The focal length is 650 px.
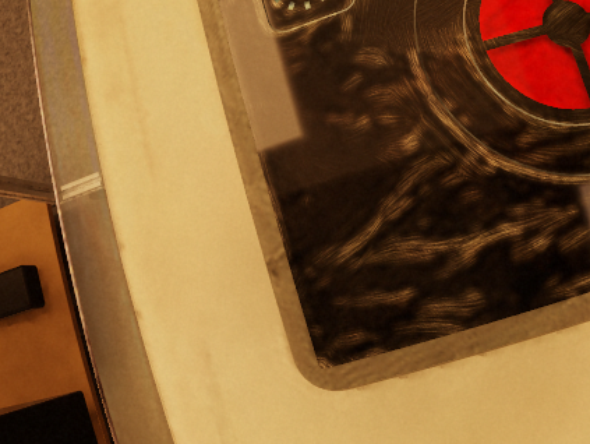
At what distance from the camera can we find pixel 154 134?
201 mm

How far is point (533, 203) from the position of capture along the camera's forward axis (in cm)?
16.7

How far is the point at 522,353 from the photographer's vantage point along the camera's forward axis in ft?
0.555

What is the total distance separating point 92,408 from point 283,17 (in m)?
0.746

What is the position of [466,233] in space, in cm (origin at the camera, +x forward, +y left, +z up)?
(17.1, -4.6, -0.3)

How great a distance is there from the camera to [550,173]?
0.166m

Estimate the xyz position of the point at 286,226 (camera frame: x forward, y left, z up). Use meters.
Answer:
(0.184, 0.002, -0.001)

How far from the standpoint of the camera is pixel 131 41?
0.674ft

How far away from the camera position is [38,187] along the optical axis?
81.1cm

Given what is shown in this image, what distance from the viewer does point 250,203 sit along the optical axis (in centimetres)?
18.8

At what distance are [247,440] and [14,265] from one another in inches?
30.34

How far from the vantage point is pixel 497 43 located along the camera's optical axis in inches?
6.77

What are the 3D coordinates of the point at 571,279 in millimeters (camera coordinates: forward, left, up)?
(163, -74, -15)

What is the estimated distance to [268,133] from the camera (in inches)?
7.36
